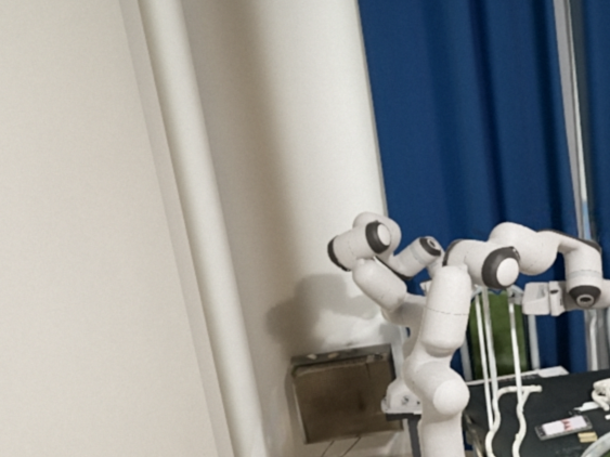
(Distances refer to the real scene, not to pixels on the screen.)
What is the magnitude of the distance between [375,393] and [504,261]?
4.999 ft

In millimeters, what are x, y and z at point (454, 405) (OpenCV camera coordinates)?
(360, 424, 1664)

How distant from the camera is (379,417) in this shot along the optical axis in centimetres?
307.9

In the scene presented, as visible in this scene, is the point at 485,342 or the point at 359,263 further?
the point at 485,342

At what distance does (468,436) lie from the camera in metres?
2.70

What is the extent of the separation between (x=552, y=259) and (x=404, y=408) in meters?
0.83

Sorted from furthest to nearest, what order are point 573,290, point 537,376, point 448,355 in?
point 537,376 → point 573,290 → point 448,355

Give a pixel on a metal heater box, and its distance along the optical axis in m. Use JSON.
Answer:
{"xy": [338, 393], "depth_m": 3.073}

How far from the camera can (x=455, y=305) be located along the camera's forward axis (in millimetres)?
1712

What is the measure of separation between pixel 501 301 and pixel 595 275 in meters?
1.07

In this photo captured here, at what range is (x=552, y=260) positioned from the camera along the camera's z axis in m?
1.84

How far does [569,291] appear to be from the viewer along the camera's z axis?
196.4 cm

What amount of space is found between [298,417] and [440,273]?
1.59 m

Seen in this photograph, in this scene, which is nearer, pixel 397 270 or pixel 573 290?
pixel 573 290

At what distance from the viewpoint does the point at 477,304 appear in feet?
6.83

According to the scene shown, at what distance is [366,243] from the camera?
7.166 ft

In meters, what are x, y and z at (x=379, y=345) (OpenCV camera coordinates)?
(0.337, 0.525, 3.125)

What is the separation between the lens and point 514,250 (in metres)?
1.74
